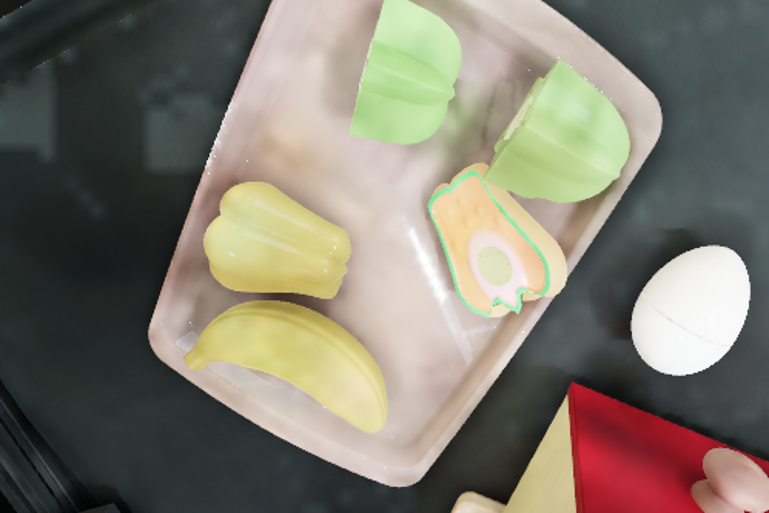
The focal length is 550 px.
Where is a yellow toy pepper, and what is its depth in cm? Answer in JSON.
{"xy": [244, 231], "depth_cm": 22.1}
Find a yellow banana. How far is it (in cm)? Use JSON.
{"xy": [344, 385], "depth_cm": 23.3}
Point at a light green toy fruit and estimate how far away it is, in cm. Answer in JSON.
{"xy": [399, 79], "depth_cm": 17.4}
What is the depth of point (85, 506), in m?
0.32
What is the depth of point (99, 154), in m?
0.25
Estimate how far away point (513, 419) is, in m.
0.26
